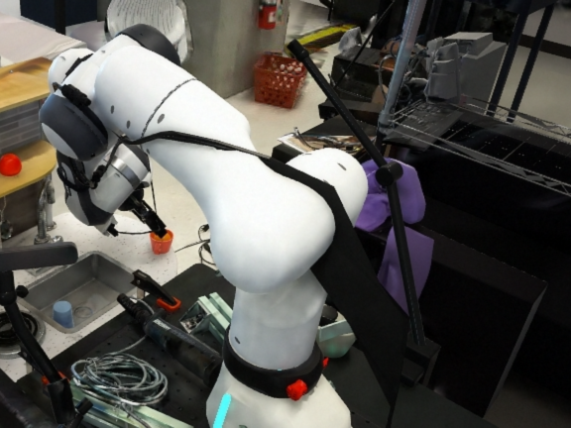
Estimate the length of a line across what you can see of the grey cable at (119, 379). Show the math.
Actual size ~ 12.2 cm
Edges: (90, 357), (152, 404)
Apparent size = sqrt((152 - 90)**2 + (404 - 357)**2) = 78 px
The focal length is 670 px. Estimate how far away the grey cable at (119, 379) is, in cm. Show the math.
Distance = focal length * actual size / apparent size = 670 * 12.2 / 78 = 104.8 cm
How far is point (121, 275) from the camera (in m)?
1.557
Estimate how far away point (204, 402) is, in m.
1.032
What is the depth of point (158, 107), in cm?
77.7
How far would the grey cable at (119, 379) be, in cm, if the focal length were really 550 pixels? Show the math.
Distance = focal length * actual size / apparent size = 550 * 12.2 / 78 = 86.0 cm
